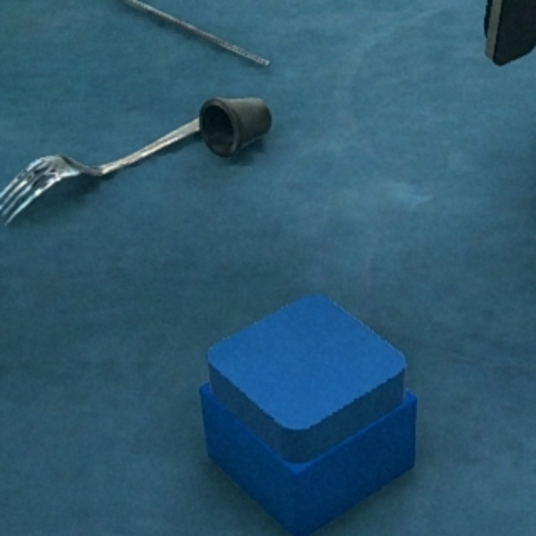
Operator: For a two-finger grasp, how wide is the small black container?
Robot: 3.9 cm
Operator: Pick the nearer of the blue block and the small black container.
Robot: the blue block
